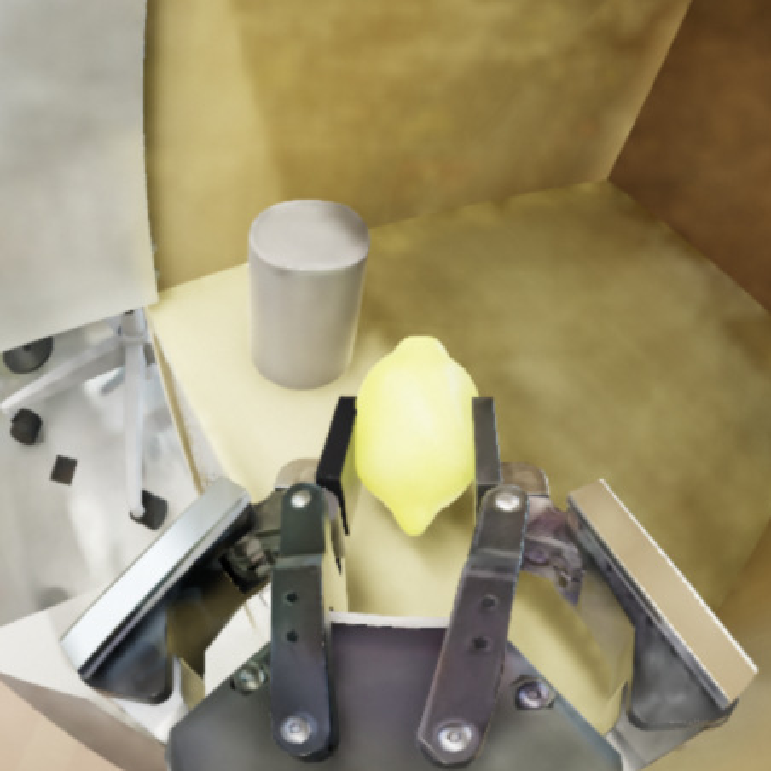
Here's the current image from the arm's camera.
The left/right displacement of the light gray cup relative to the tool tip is 1.2 in left.
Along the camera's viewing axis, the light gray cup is 6.4 in out.
